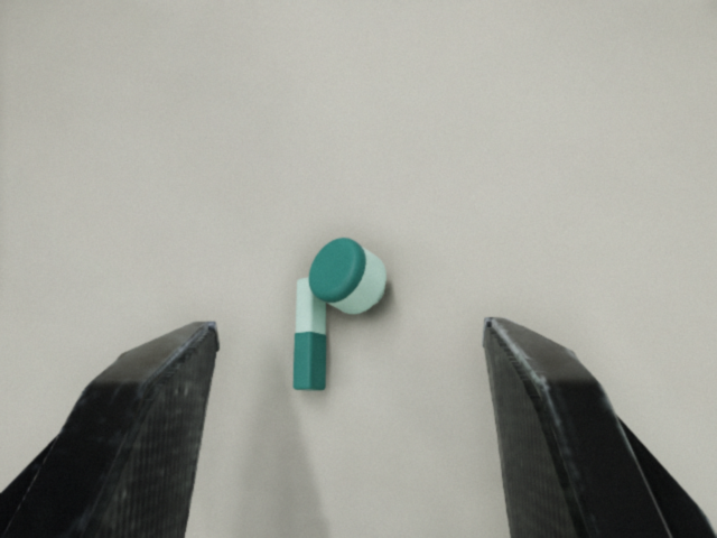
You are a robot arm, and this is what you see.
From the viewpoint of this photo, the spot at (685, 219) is 13.3 centimeters away.
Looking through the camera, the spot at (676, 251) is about 13.1 centimeters away.
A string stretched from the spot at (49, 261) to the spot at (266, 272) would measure 4.9 centimeters.
